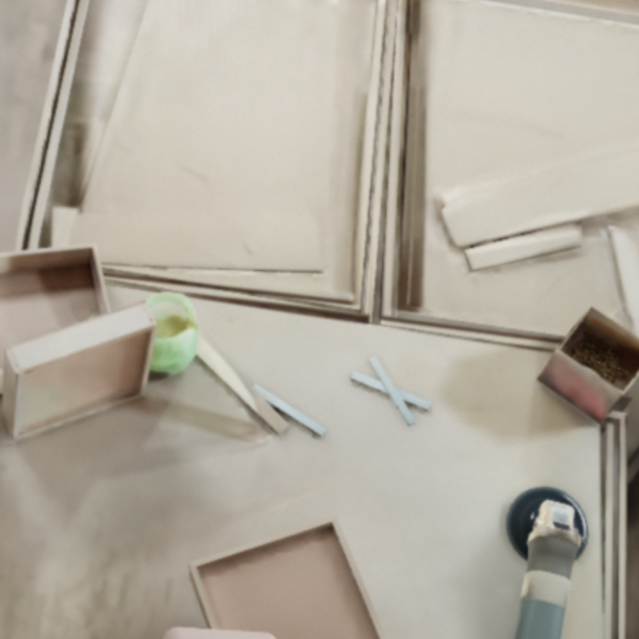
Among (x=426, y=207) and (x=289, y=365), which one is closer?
(x=289, y=365)

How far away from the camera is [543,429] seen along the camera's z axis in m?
2.430

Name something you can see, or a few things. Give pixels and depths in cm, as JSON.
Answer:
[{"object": "pale wooden square box", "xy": [320, 571], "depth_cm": 209.3}, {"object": "long plank", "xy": [549, 193], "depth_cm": 265.7}, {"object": "board sheet", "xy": [199, 172], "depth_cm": 257.0}]

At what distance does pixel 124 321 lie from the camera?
2160 mm

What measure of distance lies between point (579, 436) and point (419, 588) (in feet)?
1.175

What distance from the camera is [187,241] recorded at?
251.1 centimetres

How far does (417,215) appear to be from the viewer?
8.581ft

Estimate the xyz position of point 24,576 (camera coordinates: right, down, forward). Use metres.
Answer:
(-0.394, 0.344, 2.171)

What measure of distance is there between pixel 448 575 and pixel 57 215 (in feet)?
2.649

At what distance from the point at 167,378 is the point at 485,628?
0.570 metres

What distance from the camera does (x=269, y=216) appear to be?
100.67 inches

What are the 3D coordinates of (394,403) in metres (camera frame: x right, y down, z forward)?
(0.110, 0.123, 2.398)

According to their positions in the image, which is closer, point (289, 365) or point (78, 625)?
point (78, 625)

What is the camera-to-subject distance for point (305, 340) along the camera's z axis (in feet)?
7.978

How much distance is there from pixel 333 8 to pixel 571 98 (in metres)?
0.430

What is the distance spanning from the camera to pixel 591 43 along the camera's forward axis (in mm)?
2860

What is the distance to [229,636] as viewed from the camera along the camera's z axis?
147.8cm

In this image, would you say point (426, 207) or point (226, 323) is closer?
point (226, 323)
